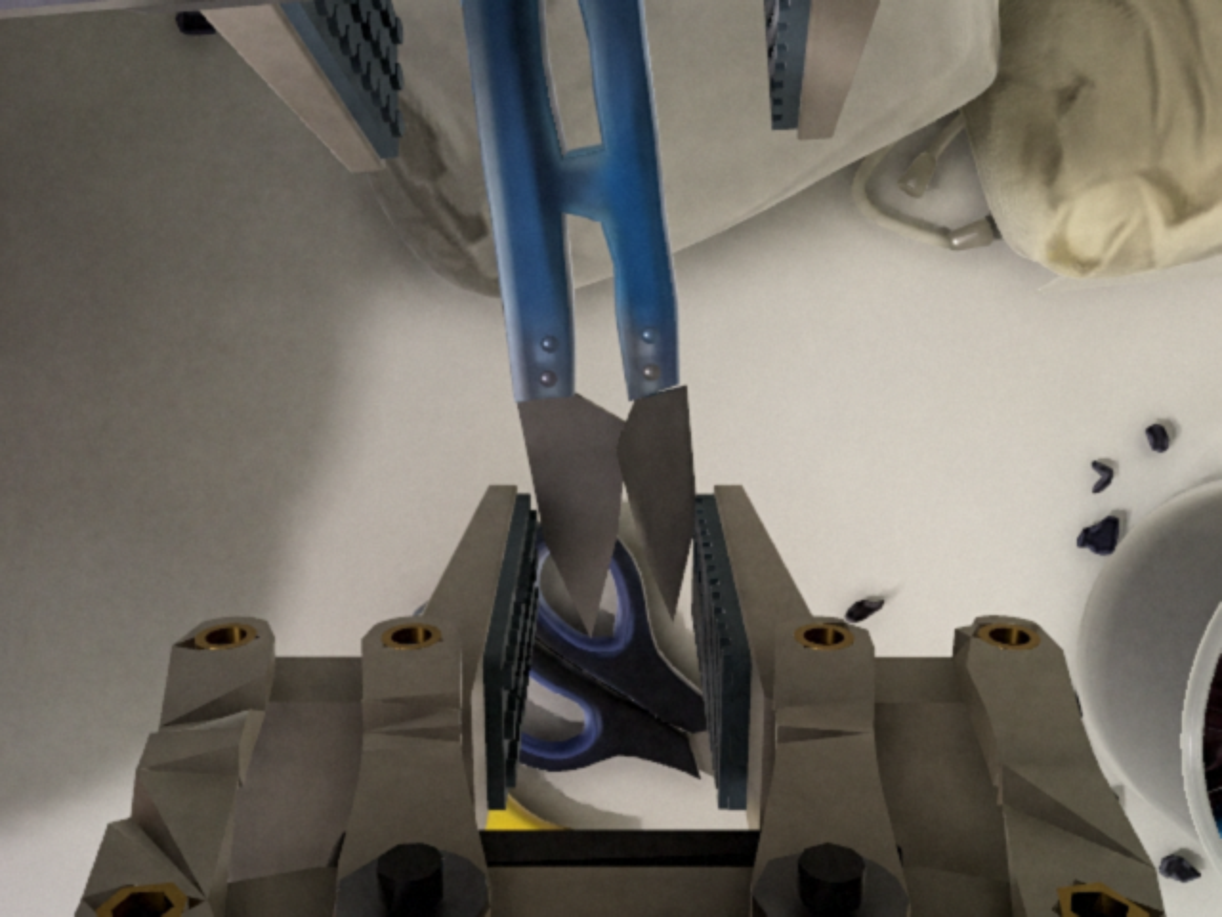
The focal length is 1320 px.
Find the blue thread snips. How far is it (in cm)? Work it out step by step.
Position in the image: (533, 178)
Edge pixels: (504, 321), (677, 299)
Apparent span = √((677 - 504)² + (321 - 299)²) = 174 px
Physical span ≈ 2.4 cm
Distance from the camera = focal length · physical span / apparent span = 1320 · 2.4 / 174 = 18.2 cm
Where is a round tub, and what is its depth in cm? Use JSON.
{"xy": [1135, 703], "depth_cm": 40.4}
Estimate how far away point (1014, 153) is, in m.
0.403
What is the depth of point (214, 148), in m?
0.391
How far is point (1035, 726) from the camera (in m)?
0.113
